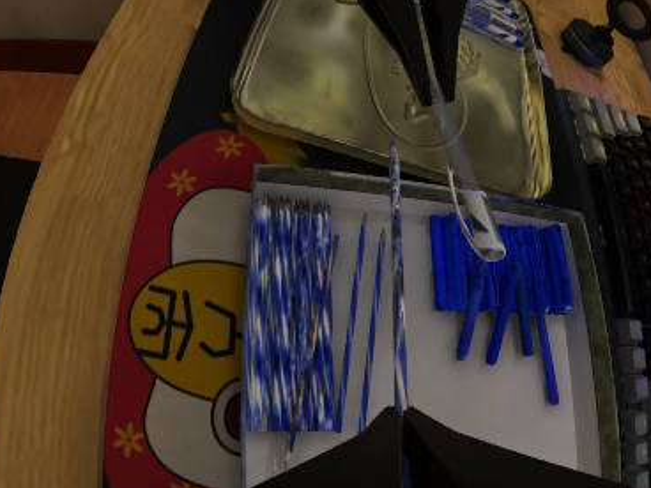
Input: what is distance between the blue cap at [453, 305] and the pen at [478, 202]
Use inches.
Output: 3.1 inches.
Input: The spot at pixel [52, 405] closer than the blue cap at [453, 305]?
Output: Yes.
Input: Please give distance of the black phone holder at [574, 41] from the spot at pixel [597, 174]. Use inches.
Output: 7.4 inches.
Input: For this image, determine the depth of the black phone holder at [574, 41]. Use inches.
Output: 14.4 inches.
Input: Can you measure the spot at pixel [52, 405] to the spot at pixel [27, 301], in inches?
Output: 2.1 inches.
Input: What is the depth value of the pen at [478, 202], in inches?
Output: 6.5 inches.
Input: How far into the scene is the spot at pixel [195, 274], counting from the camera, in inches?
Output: 8.3 inches.
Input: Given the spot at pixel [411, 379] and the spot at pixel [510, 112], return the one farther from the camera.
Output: The spot at pixel [510, 112].
